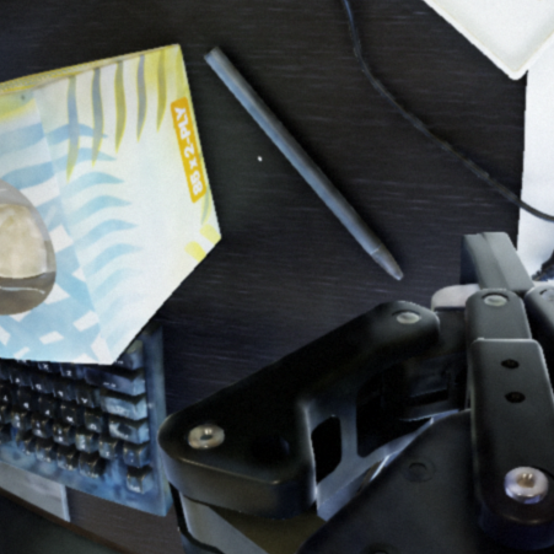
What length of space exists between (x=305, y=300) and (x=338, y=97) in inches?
4.72

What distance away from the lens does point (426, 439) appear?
0.089 meters

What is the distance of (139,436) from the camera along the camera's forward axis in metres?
0.401

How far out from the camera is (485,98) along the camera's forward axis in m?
0.284

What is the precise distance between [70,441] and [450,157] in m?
0.319

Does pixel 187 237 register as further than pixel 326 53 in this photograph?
Yes

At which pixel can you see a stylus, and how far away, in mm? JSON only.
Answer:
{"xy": [318, 184], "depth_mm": 318}

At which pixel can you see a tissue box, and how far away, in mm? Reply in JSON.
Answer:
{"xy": [103, 176], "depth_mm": 248}

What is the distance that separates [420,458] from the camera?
8.4 centimetres

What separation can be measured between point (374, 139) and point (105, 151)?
5.35 inches

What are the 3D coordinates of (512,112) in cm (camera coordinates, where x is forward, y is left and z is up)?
(28.3, -11.5, 7.9)

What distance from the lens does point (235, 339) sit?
1.280 ft

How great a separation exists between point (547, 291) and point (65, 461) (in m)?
0.397

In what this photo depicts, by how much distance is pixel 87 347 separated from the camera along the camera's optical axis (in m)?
0.249

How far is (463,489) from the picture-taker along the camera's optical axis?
0.256 feet

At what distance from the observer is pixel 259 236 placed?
1.155 ft

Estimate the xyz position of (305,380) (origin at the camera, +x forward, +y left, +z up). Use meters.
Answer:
(0.101, -0.004, -0.017)
